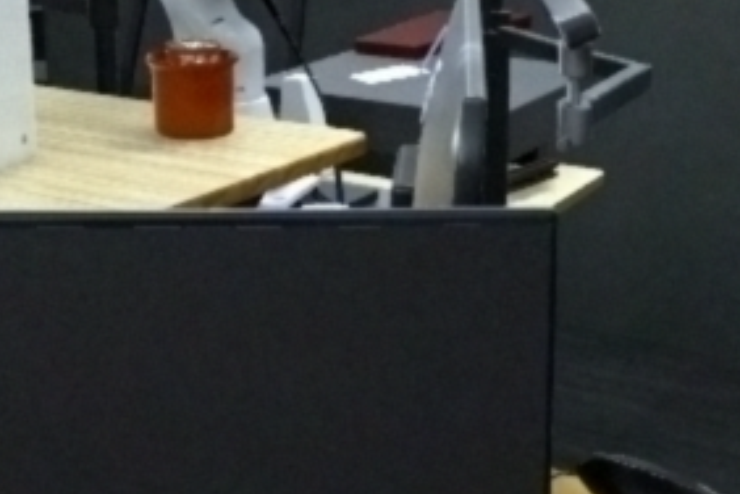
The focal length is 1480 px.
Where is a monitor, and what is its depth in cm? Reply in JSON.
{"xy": [182, 476], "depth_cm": 71.4}
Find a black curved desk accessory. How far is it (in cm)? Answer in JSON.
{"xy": [657, 490], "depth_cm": 129.7}
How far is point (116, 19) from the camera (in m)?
2.177
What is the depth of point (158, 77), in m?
1.431
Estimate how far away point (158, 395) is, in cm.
70.4
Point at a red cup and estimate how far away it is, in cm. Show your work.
Pixel: (198, 103)
Endpoints: (152, 95), (232, 95)
Size in the image = 232 - 152 = 80 px
Physical size ≈ 7.7 cm
Depth = focal length * physical size / size in the image = 1480 * 7.7 / 80 = 142.4 cm
